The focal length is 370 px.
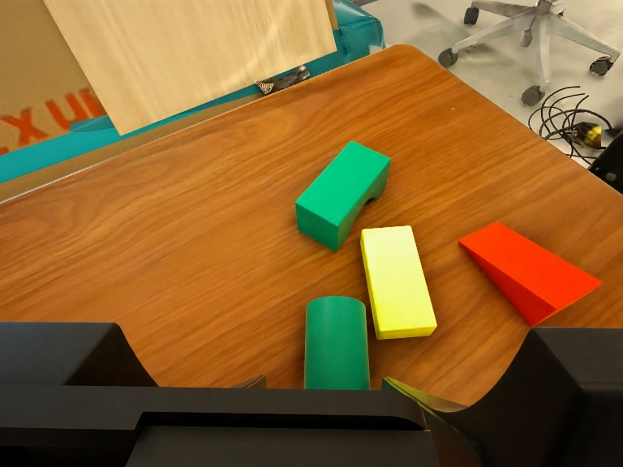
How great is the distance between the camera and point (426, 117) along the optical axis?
287 mm

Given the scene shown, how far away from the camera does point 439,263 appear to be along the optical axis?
8.58 inches

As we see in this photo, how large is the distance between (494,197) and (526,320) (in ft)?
0.276

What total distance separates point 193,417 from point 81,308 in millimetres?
207

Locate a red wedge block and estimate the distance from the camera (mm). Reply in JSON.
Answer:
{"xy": [528, 264], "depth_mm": 198}

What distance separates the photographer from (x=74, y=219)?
24.2 centimetres

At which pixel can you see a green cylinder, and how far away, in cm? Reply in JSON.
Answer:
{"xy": [324, 360], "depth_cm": 16.1}

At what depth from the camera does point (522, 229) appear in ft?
0.752

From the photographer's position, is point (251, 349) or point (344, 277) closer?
point (251, 349)

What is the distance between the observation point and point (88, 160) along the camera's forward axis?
1.016 ft

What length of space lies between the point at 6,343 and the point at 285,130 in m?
0.253

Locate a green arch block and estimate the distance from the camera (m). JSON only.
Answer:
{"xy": [364, 173], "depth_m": 0.219}

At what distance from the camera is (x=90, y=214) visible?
244 millimetres

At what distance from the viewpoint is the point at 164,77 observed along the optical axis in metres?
0.312

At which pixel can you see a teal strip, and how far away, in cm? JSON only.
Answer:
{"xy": [70, 143], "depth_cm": 30.1}

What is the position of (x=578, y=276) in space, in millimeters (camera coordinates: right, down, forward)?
(133, 21, 186)

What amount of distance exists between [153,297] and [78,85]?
0.194 m

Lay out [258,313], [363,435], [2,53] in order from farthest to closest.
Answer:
[2,53] → [258,313] → [363,435]

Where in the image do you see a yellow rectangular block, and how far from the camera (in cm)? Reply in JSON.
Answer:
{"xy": [398, 256], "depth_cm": 20.4}

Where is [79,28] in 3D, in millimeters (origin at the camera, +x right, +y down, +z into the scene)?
(-173, -152, 278)

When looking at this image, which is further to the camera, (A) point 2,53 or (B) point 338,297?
(A) point 2,53

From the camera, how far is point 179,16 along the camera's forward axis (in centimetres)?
30.2

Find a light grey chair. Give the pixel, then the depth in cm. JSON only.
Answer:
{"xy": [520, 15], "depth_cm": 143.1}
